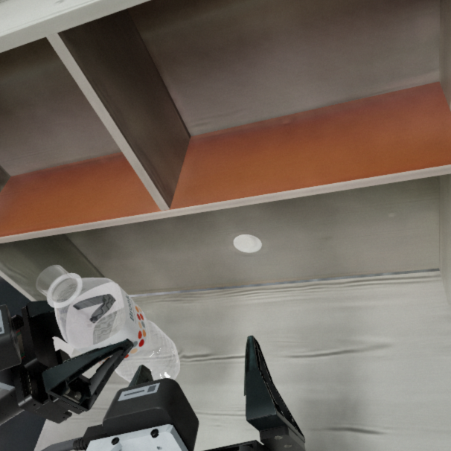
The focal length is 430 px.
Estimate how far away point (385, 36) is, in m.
0.434
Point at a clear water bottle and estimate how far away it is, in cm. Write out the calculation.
Position in the image: (108, 321)
Endpoints: (80, 351), (133, 301)
Span in pixels = sqrt((133 - 80)^2 + (351 - 301)^2) = 73 px
Actual span ≈ 7.1 cm
Depth = focal length * actual span / span in pixels = 430 * 7.1 / 73 = 41.8 cm
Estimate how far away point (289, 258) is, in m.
0.732
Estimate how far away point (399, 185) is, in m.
0.579
